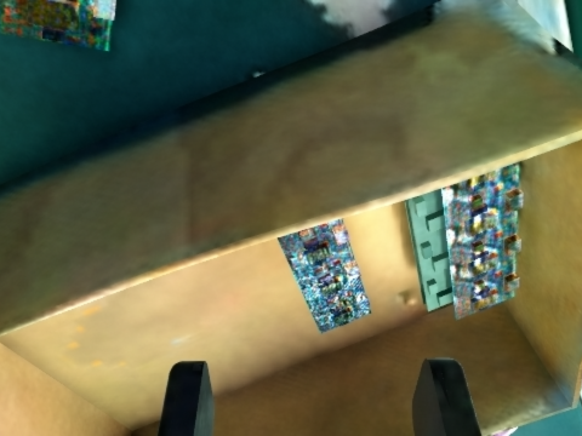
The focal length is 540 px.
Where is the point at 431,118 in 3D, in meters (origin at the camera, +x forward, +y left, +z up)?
(0.151, -0.039, 0.028)

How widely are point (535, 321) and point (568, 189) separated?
10.9 centimetres

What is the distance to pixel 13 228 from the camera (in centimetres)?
17.1

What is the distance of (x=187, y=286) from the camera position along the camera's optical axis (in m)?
0.250

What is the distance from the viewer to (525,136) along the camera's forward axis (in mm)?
136

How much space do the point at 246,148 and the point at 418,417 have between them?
90 millimetres

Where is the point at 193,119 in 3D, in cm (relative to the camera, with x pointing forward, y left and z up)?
(18.3, 3.3, 3.4)

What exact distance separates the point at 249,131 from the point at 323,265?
0.111 metres

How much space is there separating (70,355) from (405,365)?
0.177 meters

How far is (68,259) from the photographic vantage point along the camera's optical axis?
0.151m

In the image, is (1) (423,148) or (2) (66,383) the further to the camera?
(2) (66,383)

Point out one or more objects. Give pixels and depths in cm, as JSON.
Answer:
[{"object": "circuit board strip", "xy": [325, 293], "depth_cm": 27.6}]

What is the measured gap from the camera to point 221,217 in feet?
0.474

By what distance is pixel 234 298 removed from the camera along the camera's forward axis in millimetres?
265

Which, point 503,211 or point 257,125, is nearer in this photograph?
point 257,125

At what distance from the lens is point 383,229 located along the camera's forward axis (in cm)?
26.1

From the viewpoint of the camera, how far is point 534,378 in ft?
0.912

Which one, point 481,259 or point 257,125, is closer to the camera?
point 257,125
